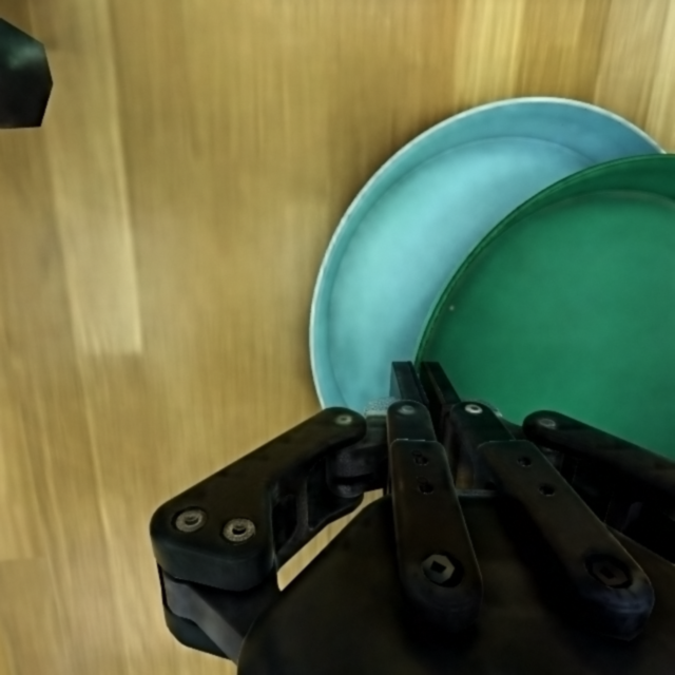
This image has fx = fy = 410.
From the camera's point of view, is pixel [57, 88] more than 0.3 m away?
=> no
How much deeper does pixel [283, 142] sit in the image than pixel [489, 602]? Reply in plain English.
=> The additional distance from the camera to pixel [283, 142], beyond pixel [489, 602], is 0.104 m.
Which of the two, pixel [126, 578] or pixel [169, 597], is further from the camera? Reply in plain English.
=> When pixel [126, 578] and pixel [169, 597] are compared by camera distance, the farther is pixel [126, 578].
I'd like the distance from the camera to pixel [338, 515]. Reply in plain English.
=> From the lens, pixel [338, 515] is about 0.111 m away.
From the camera, how far is pixel [570, 140]? Reply in plain English.
=> The distance from the camera to pixel [570, 140] comes out to 0.179 m.
